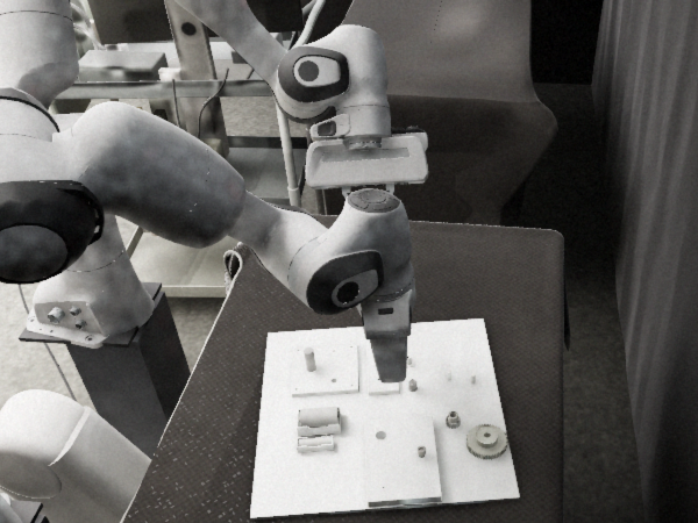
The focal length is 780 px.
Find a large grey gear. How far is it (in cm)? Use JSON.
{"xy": [486, 437], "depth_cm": 116.2}
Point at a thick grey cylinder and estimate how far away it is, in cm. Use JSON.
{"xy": [313, 414], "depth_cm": 118.8}
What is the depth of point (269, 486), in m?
1.133
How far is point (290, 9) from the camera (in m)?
2.020
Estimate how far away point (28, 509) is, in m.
1.114
